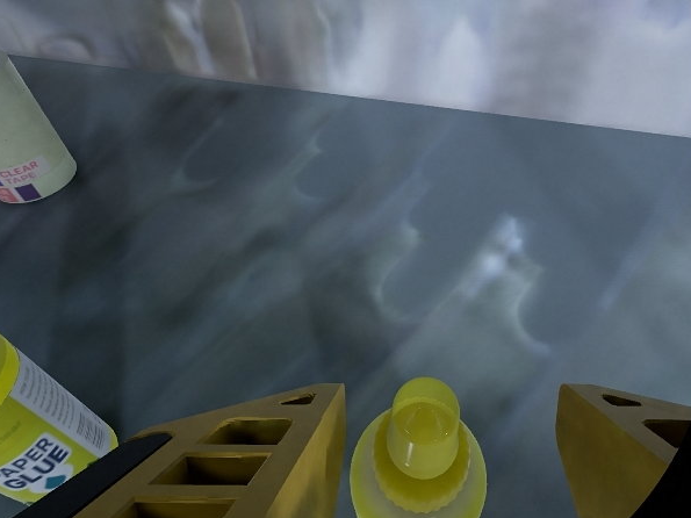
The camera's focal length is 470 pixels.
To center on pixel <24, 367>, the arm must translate left.
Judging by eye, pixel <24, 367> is 143 millimeters from the camera.
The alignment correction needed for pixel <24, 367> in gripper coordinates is 123 millimeters left and 21 millimeters down.
